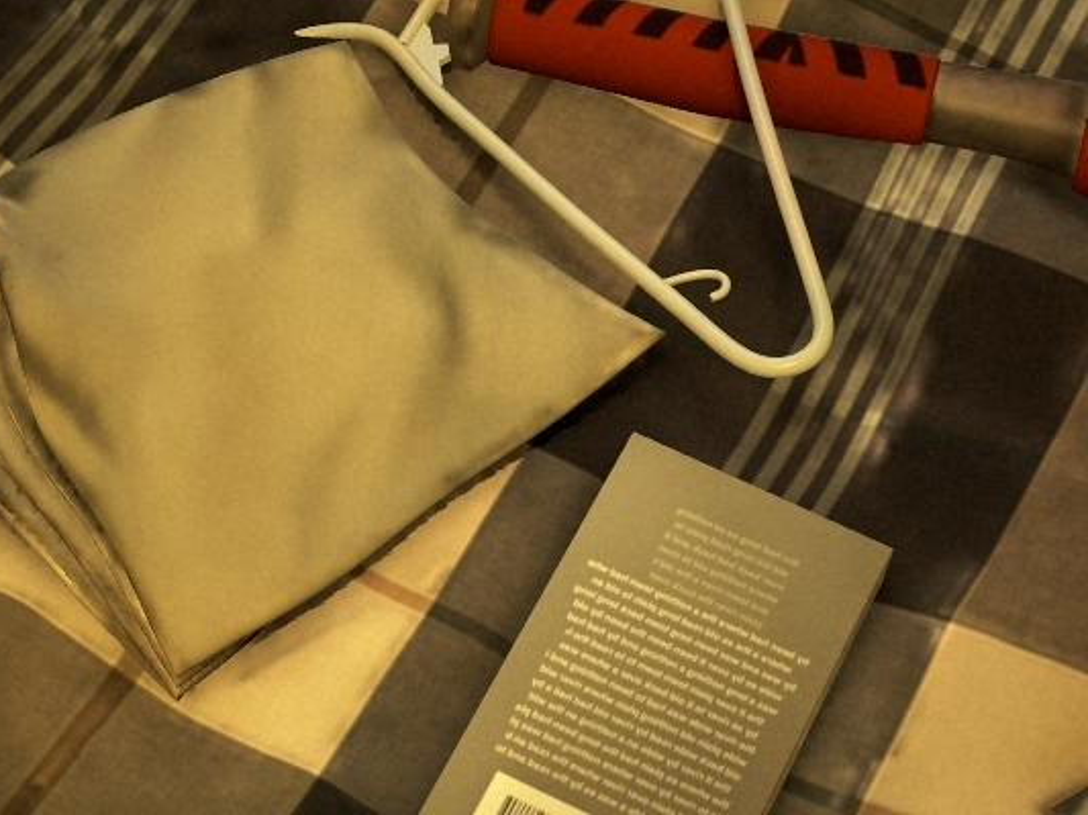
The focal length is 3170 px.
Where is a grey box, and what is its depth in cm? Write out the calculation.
Pixel: (690, 597)
Opposite edges: (528, 618), (797, 752)
Apparent size = sqrt((797 - 528)^2 + (752 - 618)^2) = 301 px
Physical size: about 10.0 cm
Depth = focal length * physical size / apparent size = 3170 * 10.0 / 301 = 105.3 cm
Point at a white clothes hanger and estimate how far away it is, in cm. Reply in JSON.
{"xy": [419, 50], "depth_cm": 122.1}
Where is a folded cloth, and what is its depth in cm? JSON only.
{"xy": [201, 266], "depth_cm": 113.5}
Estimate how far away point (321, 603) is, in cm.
109.7
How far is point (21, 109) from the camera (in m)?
1.20
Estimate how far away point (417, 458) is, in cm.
111.3
